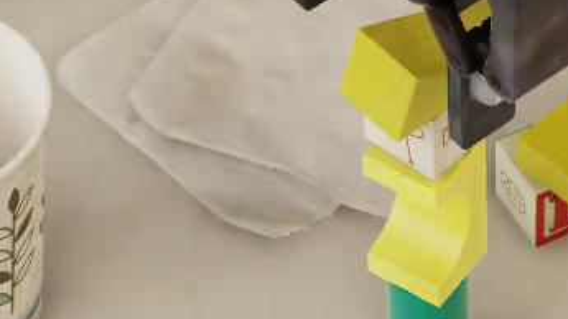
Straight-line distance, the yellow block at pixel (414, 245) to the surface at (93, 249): 0.15 meters.
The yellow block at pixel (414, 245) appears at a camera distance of 1.15 meters.
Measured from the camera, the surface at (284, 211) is 1.25 meters away.
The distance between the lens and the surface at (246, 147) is 1.26 meters.
